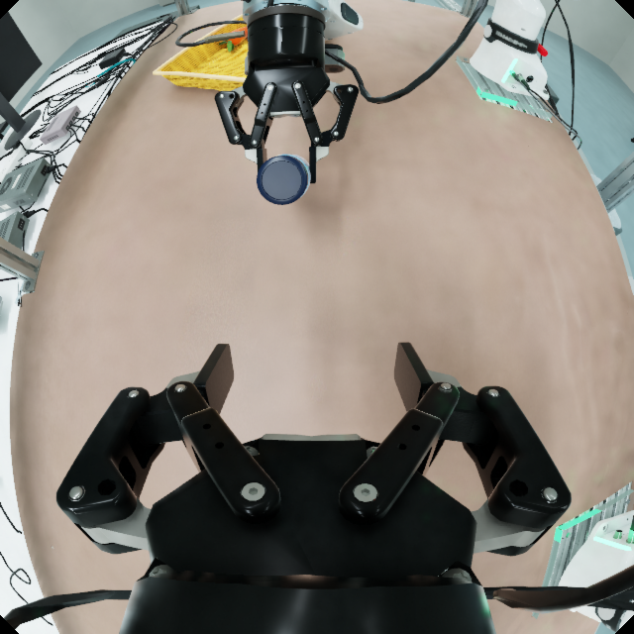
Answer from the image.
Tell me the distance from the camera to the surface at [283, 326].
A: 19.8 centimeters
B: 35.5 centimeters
B
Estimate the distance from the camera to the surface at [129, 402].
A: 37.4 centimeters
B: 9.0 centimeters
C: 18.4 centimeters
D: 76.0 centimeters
B
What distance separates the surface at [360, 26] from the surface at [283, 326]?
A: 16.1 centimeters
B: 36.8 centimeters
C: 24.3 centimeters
B
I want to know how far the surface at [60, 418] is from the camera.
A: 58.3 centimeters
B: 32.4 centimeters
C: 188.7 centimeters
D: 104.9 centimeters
B
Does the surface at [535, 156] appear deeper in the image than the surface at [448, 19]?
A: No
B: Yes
A
